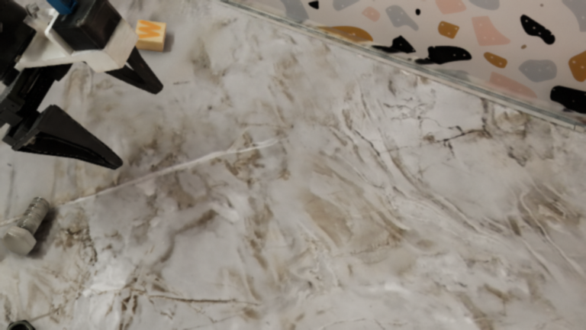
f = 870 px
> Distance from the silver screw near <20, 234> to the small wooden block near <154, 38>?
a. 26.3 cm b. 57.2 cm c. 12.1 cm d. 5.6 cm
a
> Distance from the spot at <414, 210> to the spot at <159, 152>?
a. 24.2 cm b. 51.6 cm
a
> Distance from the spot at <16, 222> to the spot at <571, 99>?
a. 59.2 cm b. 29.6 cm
a
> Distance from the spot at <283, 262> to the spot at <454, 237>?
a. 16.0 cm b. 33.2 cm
a
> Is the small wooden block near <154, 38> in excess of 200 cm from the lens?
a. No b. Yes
a
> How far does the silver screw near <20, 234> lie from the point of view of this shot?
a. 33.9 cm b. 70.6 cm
b
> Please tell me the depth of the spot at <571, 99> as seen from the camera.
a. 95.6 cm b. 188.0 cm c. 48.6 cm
a
